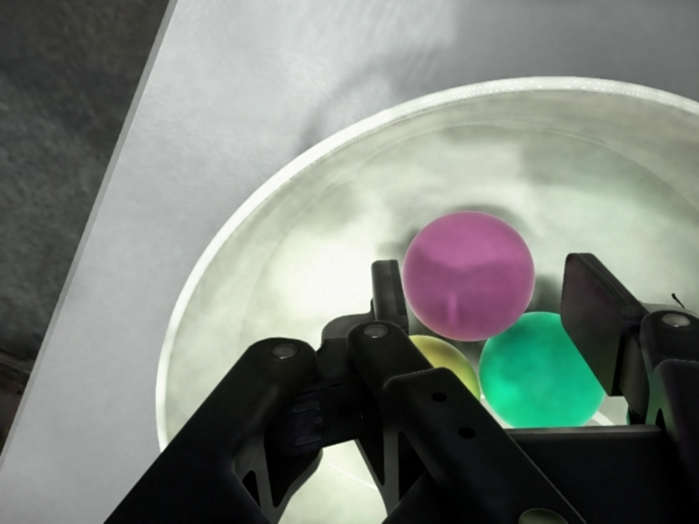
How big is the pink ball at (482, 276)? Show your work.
Physical size ≈ 3.8 cm
Endpoints: (402, 276), (534, 276)
Size in pixels = 534 − 402 = 132 px
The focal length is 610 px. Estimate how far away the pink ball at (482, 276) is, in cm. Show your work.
Distance from the camera = focal length × physical size / size in pixels = 610 × 3.8 / 132 = 17.6 cm
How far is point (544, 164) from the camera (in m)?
0.180
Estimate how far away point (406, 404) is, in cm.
9.5
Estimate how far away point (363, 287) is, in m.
0.209
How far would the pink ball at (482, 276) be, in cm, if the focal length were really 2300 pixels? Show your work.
Distance from the camera = focal length × physical size / size in pixels = 2300 × 3.8 / 132 = 66.2 cm
